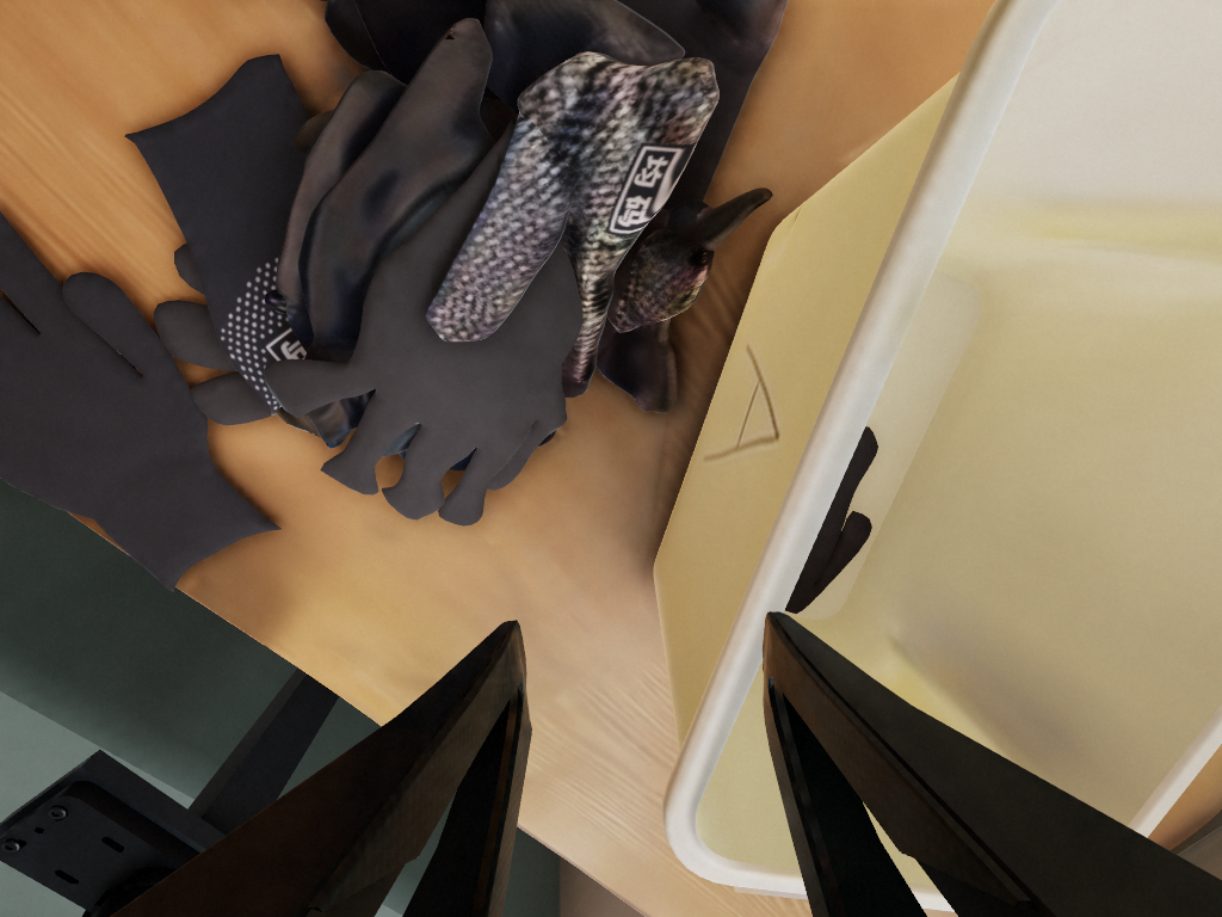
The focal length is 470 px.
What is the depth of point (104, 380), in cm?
22.6
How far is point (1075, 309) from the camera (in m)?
0.224
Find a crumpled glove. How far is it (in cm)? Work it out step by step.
Pixel: (641, 139)
Endpoints: (500, 166), (641, 230)
Span in pixels = √((641 - 500)² + (230 - 166)²) = 155 px
Actual span ≈ 5.5 cm
Distance = focal length · actual span / span in pixels = 470 · 5.5 / 155 = 16.7 cm
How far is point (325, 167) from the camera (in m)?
0.169
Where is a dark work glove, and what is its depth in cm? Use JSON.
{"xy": [116, 428], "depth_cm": 23.2}
